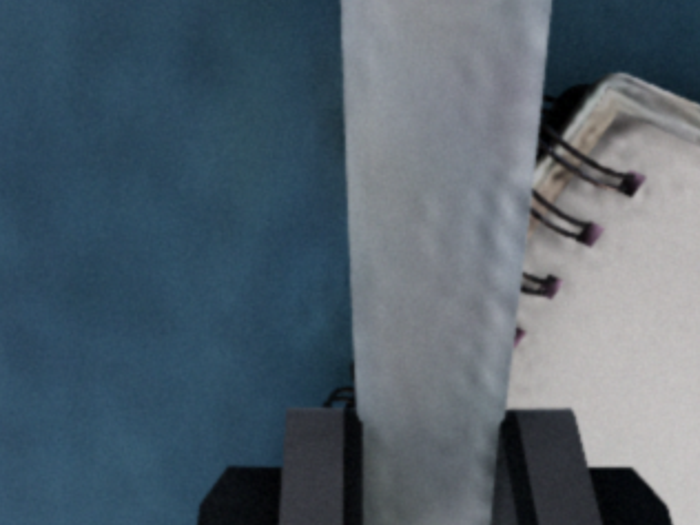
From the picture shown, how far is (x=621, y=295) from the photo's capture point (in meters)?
0.180

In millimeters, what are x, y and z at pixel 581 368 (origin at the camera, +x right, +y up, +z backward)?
(29, -14, -185)

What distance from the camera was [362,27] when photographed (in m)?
0.104

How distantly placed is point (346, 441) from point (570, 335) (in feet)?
0.220

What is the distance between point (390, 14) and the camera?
10.4 cm

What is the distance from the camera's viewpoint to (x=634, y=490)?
0.403ft

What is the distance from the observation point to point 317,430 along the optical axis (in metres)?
0.123

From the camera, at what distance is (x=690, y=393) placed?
0.618 ft

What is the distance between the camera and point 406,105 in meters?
0.107

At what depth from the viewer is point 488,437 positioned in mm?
124

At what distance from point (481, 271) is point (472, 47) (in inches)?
0.75

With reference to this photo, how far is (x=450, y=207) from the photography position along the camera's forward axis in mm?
112

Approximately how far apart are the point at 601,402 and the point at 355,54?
0.095 m

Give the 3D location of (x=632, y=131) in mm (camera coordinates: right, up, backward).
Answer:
(32, 15, -168)

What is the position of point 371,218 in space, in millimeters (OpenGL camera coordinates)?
(2, 3, -112)
